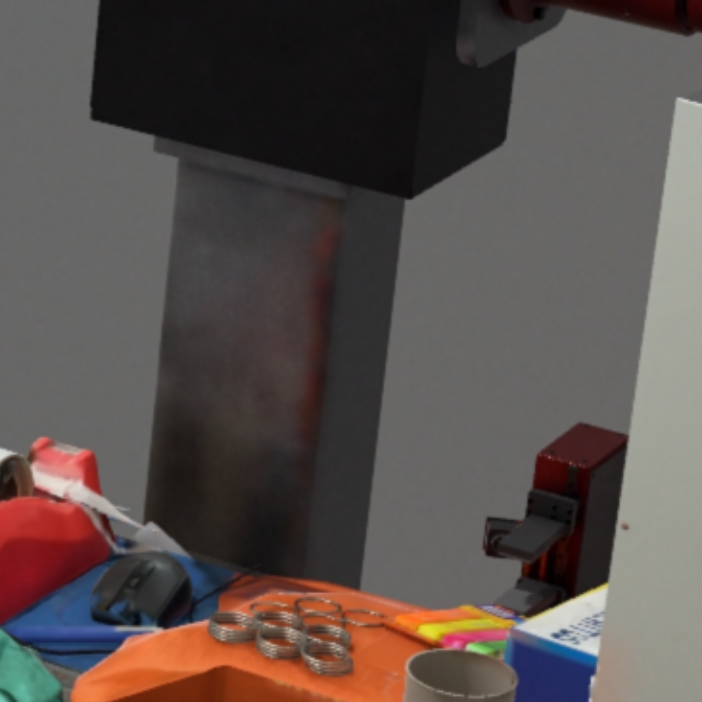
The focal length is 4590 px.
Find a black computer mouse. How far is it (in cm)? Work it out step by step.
Location: (137, 589)
Edge pixels: (94, 587), (191, 590)
Apparent size = √((191 - 94)² + (590 - 587)²) = 97 px
Actual size ≈ 7.5 cm
Depth = focal length · actual size / apparent size = 4590 · 7.5 / 97 = 354.9 cm
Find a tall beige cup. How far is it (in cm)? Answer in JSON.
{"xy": [440, 701], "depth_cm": 303.8}
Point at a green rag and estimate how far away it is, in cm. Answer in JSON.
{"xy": [16, 697], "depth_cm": 323.4}
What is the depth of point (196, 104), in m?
3.578
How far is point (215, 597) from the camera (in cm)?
346.8
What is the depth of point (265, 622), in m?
3.329
